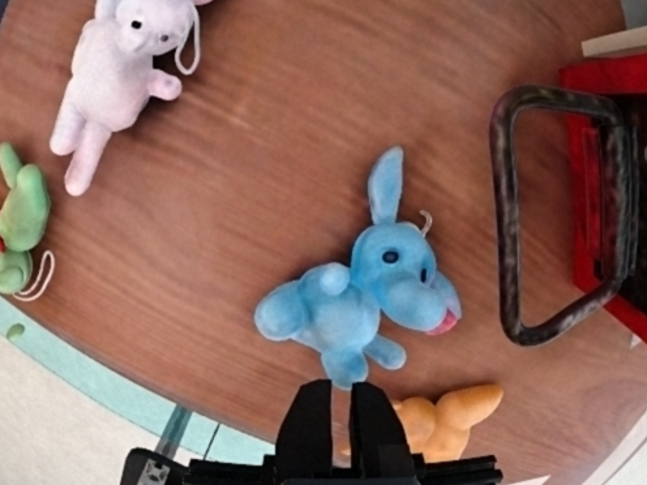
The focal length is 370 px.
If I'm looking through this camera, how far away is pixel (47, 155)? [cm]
14.8
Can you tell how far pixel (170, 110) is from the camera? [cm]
14.4
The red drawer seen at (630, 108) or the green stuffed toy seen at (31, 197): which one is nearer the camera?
red drawer
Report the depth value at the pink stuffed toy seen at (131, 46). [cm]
11.0
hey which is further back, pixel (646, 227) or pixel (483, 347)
pixel (483, 347)
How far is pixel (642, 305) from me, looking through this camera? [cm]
10.7
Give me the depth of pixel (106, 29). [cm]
10.8
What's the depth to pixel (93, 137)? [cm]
11.8
